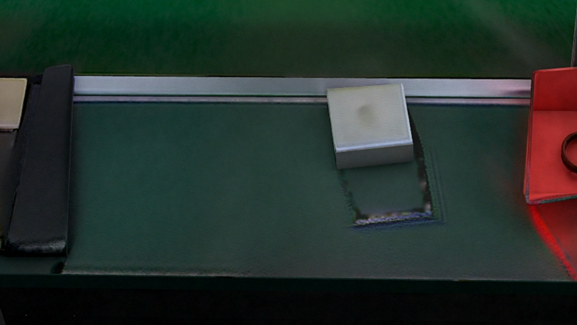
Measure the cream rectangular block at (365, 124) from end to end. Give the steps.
Actual size ≈ 12.1 cm
Edge pixels: (331, 129), (409, 120)
Apparent size = √((409 − 331)² + (129 − 120)²) = 79 px
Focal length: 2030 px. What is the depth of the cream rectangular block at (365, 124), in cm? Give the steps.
Distance from the camera = focal length × actual size / apparent size = 2030 × 12.1 / 79 = 310.9 cm
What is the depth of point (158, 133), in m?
3.207
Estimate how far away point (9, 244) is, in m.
3.054
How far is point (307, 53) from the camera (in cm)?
330.2
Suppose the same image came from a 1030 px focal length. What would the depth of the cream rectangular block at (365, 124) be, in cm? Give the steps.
Distance from the camera = focal length × actual size / apparent size = 1030 × 12.1 / 79 = 157.8 cm
